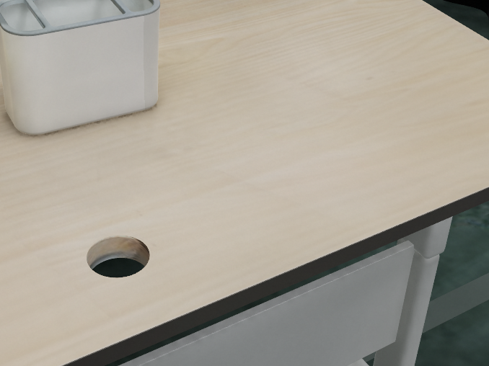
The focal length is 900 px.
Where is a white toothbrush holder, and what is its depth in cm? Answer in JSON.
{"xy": [81, 58], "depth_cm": 83.2}
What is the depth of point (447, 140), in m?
0.899
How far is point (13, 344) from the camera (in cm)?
64.4
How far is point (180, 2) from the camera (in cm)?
111.2
